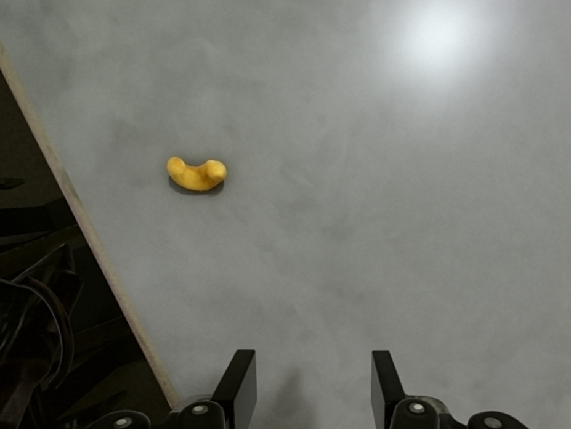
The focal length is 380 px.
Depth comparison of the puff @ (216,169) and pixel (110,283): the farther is pixel (110,283).
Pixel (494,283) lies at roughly 25.8cm from the camera.
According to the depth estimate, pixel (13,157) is 110.3cm from the camera.
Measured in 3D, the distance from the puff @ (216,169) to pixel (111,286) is 12.3cm.
